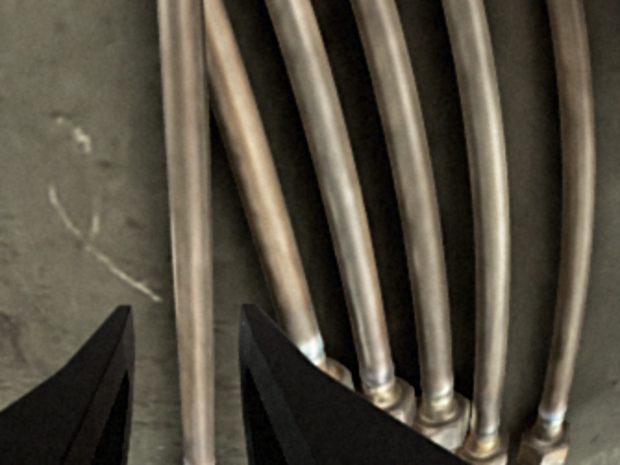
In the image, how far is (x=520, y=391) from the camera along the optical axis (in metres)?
0.23

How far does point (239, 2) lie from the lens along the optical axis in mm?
149

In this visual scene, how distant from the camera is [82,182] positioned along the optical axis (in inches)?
6.57

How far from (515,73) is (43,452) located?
6.99 inches

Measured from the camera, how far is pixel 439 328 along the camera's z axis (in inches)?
7.14

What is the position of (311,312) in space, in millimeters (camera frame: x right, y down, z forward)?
(1, 28, 178)

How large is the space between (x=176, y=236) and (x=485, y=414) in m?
0.15

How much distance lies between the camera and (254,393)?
102mm

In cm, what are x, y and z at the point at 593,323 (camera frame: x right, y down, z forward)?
(13.6, 4.8, 21.8)

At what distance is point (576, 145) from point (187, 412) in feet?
0.56

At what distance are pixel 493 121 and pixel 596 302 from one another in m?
0.12

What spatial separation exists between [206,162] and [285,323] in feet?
0.21

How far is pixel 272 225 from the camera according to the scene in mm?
160

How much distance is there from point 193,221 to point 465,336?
5.05 inches

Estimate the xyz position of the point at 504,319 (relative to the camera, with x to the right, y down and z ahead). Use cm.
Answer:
(7.5, 3.5, 18.4)

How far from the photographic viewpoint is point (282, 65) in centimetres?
15.9

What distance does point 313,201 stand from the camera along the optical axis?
0.18 m

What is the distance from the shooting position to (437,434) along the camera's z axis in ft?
0.65
